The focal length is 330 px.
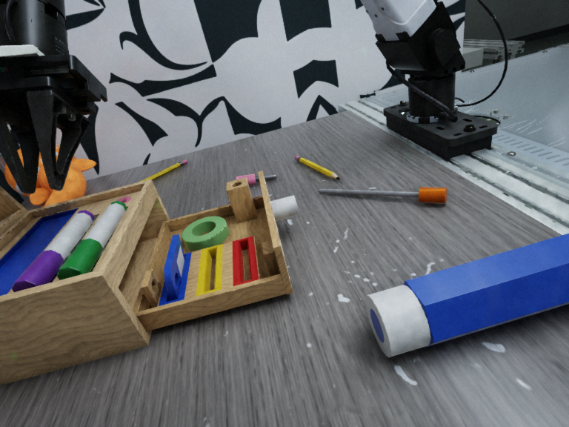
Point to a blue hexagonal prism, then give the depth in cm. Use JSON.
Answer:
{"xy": [524, 277], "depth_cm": 20.2}

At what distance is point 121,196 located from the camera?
376 mm

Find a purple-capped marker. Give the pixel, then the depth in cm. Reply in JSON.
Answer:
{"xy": [65, 244], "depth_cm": 28.7}

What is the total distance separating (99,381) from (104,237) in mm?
115

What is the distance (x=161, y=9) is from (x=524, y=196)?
67.4 cm

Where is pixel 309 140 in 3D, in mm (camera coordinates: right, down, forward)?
(46, -135, 612)

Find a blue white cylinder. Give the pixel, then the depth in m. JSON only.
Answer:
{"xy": [404, 319], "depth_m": 0.199}

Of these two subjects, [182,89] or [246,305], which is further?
[182,89]

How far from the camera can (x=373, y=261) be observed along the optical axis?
300 mm

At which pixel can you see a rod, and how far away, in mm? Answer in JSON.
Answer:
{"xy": [424, 196], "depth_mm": 351}

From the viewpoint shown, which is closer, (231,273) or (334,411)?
(334,411)

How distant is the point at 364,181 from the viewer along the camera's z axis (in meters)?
0.43

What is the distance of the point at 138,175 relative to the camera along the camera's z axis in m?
0.65

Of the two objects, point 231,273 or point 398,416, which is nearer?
point 398,416

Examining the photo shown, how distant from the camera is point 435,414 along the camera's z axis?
184mm

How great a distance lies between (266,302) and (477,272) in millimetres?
162

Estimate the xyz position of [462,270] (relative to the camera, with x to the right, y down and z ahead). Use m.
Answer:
(0.116, 0.037, 0.215)

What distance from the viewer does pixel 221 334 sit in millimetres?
265

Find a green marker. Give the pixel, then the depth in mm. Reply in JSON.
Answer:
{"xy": [75, 261], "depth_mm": 249}

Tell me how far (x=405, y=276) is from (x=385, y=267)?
0.78 inches

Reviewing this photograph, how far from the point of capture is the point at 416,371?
0.21m

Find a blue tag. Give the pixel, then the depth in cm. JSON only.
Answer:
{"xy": [173, 274], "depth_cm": 27.7}

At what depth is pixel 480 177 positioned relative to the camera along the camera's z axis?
1.287 feet
